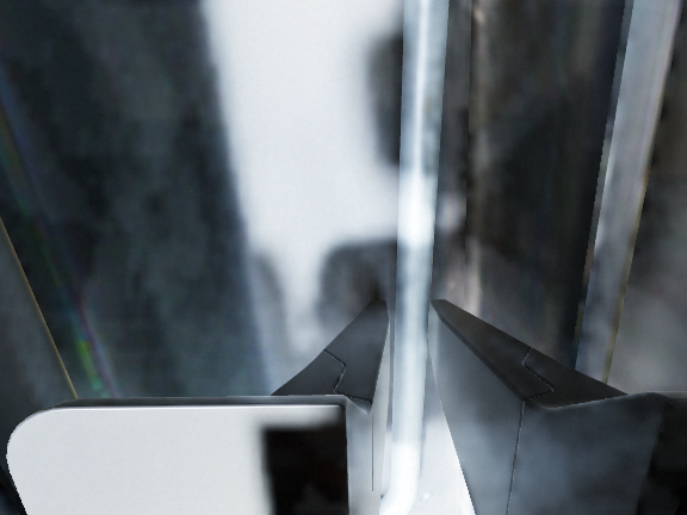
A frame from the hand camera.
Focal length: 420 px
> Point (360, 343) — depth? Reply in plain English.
Relative to the camera, point (360, 343) sits at a depth of 7.7 cm.
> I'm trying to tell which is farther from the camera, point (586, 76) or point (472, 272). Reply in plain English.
Of point (586, 76) and point (472, 272), the camera is farther from point (472, 272).
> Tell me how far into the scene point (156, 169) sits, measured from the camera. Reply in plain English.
The z-distance from the camera to point (156, 169) is 8.1 cm.
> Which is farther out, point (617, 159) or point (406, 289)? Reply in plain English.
When point (617, 159) and point (406, 289) are compared by camera distance, the farther is point (406, 289).
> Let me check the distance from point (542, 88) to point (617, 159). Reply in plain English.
From point (542, 88) to point (617, 159) it is 2.5 cm.
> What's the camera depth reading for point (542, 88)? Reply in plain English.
Point (542, 88) lies at roughly 7.6 cm from the camera.
